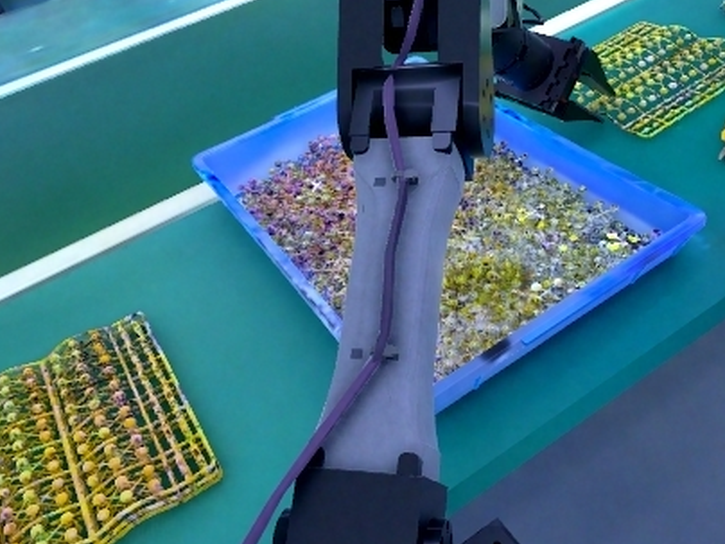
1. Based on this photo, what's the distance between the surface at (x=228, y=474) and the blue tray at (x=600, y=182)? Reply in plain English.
44.0 cm or so.
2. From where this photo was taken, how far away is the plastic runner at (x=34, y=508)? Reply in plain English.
It's about 56.2 cm away.
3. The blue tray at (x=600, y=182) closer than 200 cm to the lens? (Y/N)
Y
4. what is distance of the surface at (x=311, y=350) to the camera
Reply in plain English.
Roughly 65.6 cm.
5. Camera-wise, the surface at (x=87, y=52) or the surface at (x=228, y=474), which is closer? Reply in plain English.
The surface at (x=228, y=474) sits closer.
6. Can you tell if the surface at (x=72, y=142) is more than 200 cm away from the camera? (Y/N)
N
